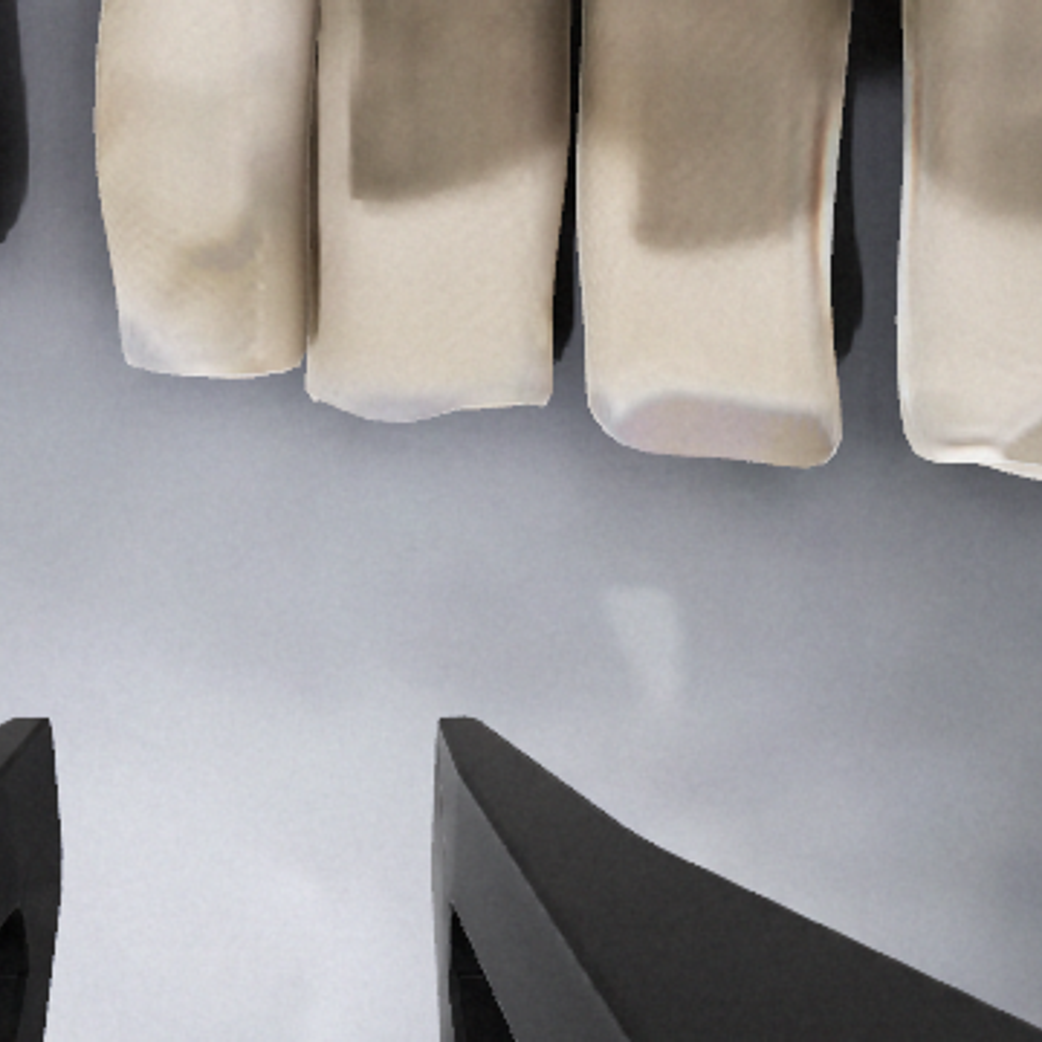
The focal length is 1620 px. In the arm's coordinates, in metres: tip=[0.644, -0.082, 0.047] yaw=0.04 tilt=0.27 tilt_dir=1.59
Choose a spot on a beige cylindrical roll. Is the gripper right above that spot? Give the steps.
Beige cylindrical roll: at (994, 308)
Going straight down, the gripper lands at: (268, 578)
Offset right in the image ≈ 0.075 m
Offset up in the image ≈ 0.033 m
Image right, in the arm's axes = (cos(yaw), sin(yaw)) = (cos(0.04), sin(0.04)) = (0.999, 0.040)
Image up, in the arm's axes = (-sin(yaw), cos(yaw)) = (-0.040, 0.999)
Move = offset right × image right + offset up × image up = 0.075 × (0.999, 0.040) + 0.033 × (-0.040, 0.999) = (0.074, 0.036) m
Target = tip + move = (0.644, -0.082) + (0.074, 0.036) = (0.718, -0.046) m
Length of the move = √(0.074² + 0.036²) = 0.082 m
Lined up (within 0.02 m)? 0.082 ≥ 0.02, so no
